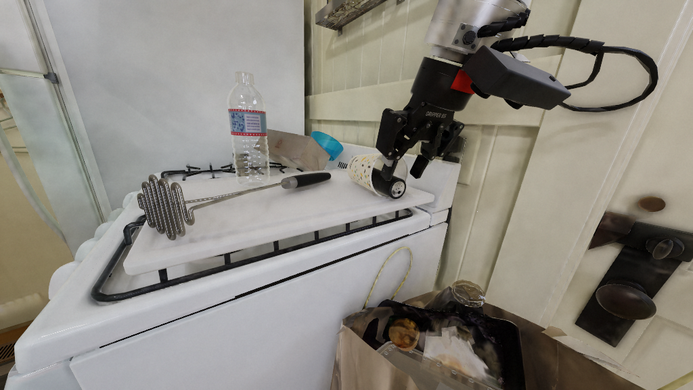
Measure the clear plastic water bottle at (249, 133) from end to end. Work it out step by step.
Real size ~ 17.9 cm
Edge pixels: (243, 82), (256, 186)
Size in pixels = sqrt((256 - 243)**2 + (186 - 82)**2) = 105 px
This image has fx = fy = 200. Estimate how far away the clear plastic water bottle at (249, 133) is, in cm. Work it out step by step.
Depth = focal length * real size / size in pixels = 200 * 17.9 / 105 = 34.1 cm
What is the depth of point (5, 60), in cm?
44.1
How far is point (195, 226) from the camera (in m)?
0.238
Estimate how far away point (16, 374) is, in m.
0.154
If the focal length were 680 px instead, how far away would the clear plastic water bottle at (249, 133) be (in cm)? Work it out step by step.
Depth = focal length * real size / size in pixels = 680 * 17.9 / 105 = 115.9 cm
